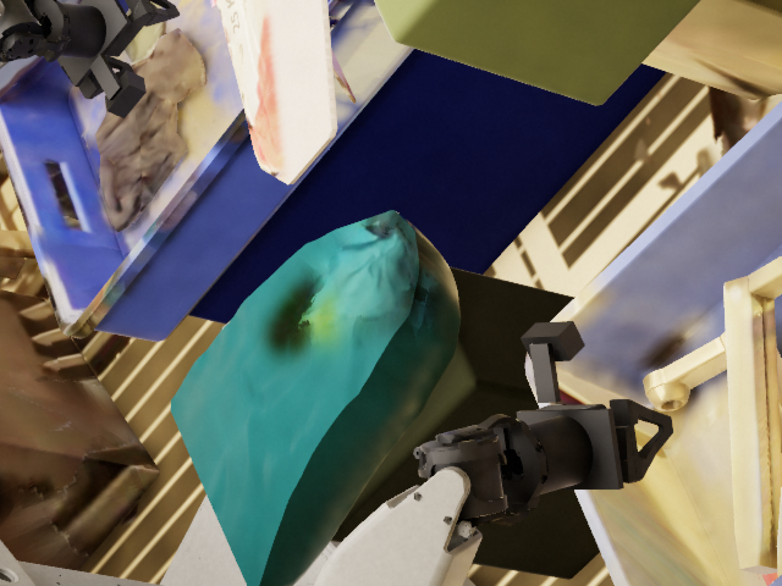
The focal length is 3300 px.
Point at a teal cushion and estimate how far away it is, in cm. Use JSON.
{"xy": [297, 366], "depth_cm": 319.8}
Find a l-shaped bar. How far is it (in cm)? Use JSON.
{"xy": [705, 361], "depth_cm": 297.0}
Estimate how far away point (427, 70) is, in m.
3.476
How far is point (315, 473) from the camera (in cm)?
319.1
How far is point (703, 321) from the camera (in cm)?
302.4
